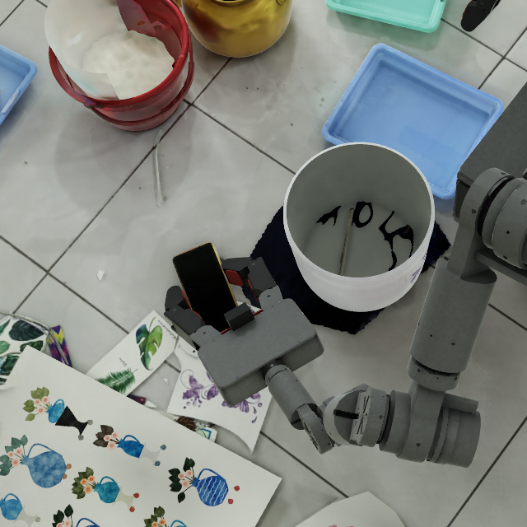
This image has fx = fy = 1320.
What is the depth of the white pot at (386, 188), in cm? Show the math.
Physical span ≈ 28.3 cm
Edge pixels: (359, 142), (359, 312)
Apparent span = 312 − 142 = 170 px
Distance from the camera = focal length × physical span ÷ apparent span = 1320 × 28.3 ÷ 170 = 219.7 cm
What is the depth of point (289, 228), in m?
2.169
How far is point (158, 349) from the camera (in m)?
2.279
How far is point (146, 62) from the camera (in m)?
2.371
